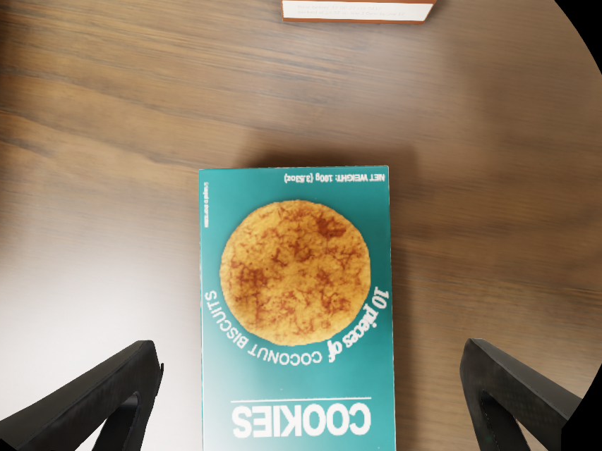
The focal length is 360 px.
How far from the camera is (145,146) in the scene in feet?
0.613

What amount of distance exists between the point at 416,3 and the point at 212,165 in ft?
0.416

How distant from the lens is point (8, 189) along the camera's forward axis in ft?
0.611

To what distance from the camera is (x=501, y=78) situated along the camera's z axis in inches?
7.37

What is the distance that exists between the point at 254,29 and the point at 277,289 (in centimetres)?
13.7

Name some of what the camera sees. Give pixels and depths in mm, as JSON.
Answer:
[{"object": "teal cookie box", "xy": [322, 235], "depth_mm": 142}]

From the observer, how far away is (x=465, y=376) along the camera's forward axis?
10.1 centimetres

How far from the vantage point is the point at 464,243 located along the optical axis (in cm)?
18.5

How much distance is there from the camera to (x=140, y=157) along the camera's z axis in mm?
187

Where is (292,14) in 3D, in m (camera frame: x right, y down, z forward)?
(-0.004, -0.106, 0.181)

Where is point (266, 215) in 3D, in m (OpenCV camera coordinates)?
(-0.014, -0.004, 0.142)

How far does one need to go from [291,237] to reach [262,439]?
0.260 ft

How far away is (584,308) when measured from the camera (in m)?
0.184

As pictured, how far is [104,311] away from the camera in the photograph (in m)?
0.185

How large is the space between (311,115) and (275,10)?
0.191 feet
